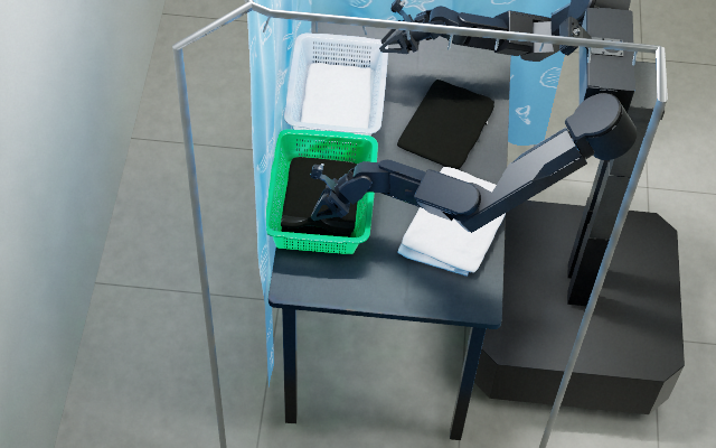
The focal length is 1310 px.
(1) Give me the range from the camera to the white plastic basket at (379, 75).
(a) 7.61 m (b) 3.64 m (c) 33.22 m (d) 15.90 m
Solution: b
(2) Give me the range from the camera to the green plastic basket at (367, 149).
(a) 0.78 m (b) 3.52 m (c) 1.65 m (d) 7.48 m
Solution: b
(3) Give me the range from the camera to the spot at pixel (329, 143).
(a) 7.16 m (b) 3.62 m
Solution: b
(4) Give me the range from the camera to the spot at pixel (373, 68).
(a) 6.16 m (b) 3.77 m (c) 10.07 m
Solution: b
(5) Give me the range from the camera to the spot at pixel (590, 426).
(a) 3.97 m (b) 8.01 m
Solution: a
